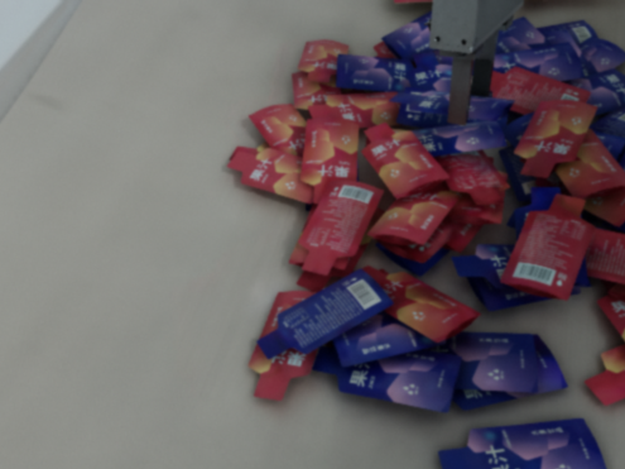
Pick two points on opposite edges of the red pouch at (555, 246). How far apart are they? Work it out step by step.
Actual size ≈ 6.5 cm
Edge pixels: (520, 233), (584, 257)
Size in pixels = sqrt((584 - 520)^2 + (257 - 233)^2) = 68 px
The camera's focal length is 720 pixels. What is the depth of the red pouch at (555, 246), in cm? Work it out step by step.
Distance from the camera = focal length * actual size / size in pixels = 720 * 6.5 / 68 = 68.8 cm
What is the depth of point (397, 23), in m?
1.109
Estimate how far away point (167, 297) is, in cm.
80.0
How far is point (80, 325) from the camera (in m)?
0.787
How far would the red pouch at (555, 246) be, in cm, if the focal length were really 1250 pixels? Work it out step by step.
Distance from the camera = focal length * actual size / size in pixels = 1250 * 6.5 / 68 = 119.5 cm
